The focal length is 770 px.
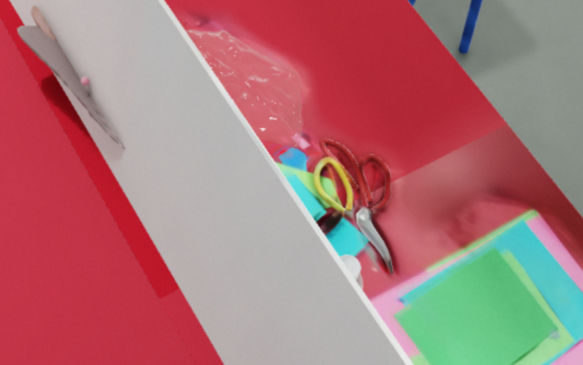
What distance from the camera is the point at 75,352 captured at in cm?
104.8

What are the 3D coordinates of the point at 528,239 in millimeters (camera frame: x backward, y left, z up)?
(-1238, -384, -92)

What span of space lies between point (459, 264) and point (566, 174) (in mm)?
1185

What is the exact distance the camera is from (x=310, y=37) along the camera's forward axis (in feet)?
4.522

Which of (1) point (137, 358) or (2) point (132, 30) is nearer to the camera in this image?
(2) point (132, 30)

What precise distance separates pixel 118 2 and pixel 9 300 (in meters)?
0.436

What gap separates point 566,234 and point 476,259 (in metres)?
0.175

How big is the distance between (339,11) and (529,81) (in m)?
1.171

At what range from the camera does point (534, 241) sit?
123.8 cm

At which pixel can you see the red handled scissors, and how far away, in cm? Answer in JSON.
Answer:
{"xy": [366, 226], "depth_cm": 120.3}

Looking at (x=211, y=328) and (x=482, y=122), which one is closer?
(x=211, y=328)

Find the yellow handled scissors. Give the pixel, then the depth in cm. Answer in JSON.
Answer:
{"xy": [332, 219], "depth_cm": 119.0}

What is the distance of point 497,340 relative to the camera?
1142mm

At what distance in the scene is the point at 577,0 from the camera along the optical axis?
2.601 m

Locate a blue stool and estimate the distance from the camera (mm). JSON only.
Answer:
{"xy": [468, 26], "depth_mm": 2298}

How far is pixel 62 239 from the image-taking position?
1125mm

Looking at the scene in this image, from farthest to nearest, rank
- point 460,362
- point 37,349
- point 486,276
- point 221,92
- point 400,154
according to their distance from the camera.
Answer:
point 400,154, point 486,276, point 460,362, point 37,349, point 221,92

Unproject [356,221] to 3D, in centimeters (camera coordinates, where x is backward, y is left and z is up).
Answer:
(-121.0, -10.1, -6.1)

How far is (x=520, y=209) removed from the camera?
4.155ft

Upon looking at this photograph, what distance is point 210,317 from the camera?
1.054m
